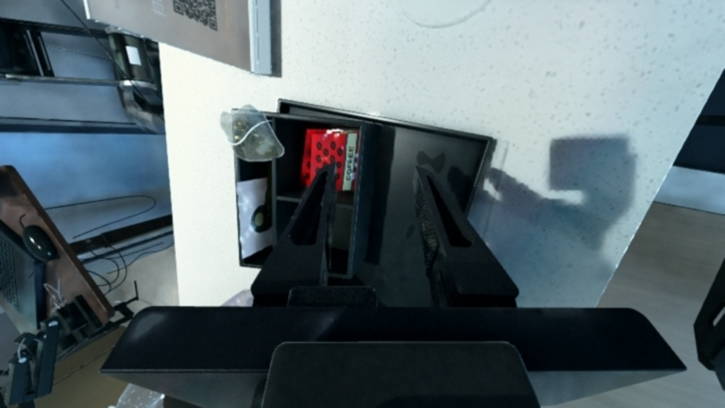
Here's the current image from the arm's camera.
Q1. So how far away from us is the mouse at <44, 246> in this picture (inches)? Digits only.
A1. 26.3

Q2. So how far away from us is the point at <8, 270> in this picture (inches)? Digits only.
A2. 30.3

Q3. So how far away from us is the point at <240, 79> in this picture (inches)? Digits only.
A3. 12.6

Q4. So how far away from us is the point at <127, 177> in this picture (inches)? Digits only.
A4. 51.6

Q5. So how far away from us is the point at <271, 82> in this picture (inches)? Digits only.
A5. 12.1

